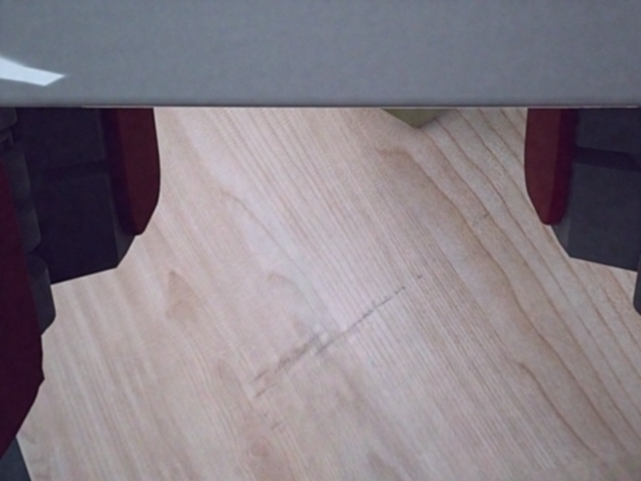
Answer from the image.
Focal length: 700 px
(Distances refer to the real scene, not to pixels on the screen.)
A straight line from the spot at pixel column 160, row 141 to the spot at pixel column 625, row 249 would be 0.399 m long.
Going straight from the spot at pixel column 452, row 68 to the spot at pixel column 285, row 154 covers 0.377 m.
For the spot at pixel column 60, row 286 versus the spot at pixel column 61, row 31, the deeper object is the spot at pixel column 60, row 286.
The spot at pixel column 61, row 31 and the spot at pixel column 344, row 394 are 0.351 m apart.
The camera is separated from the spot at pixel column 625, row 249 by 0.107 m.
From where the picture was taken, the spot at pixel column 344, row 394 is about 0.379 m away.
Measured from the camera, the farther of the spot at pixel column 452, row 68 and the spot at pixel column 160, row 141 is the spot at pixel column 160, row 141.
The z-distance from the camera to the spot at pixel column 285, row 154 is 0.416 m.
